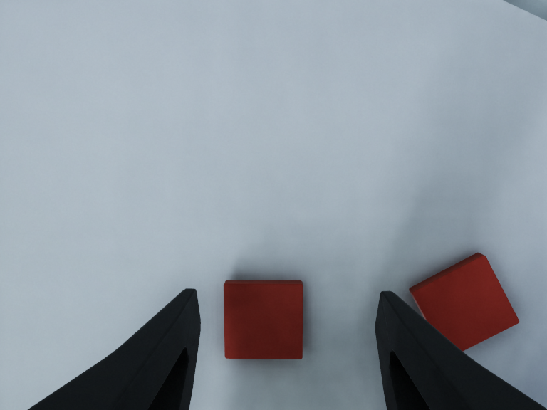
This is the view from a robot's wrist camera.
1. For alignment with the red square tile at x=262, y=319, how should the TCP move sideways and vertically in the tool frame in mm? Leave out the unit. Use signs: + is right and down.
-8, 20
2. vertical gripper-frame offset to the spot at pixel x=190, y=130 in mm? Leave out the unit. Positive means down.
-34
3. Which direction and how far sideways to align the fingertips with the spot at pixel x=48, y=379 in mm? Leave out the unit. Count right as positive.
-82
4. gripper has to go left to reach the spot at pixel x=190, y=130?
Yep.
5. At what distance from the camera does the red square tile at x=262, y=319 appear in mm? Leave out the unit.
131
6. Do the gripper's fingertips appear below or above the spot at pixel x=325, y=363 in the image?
Above.
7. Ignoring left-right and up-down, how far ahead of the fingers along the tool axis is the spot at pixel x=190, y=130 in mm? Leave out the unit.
43
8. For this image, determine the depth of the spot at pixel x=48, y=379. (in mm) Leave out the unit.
140
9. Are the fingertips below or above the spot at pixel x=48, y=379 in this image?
Above.
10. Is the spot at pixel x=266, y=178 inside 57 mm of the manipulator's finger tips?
Yep.
